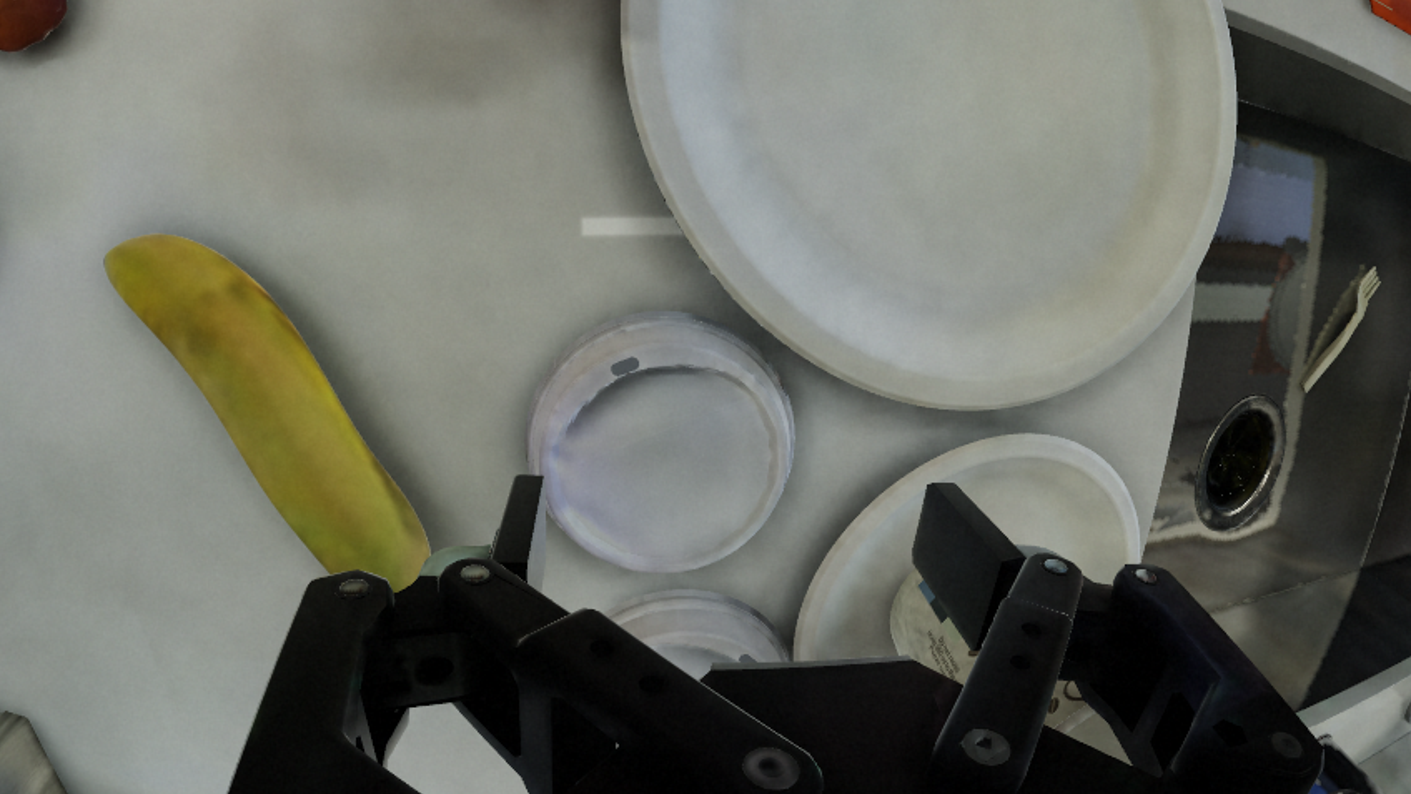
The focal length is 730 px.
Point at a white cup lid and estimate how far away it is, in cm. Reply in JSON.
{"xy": [661, 460], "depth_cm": 22.2}
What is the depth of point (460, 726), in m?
0.27
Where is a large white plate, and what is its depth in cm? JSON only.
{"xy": [959, 55], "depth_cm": 20.2}
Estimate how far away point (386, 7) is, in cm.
19.8
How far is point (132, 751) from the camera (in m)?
0.28
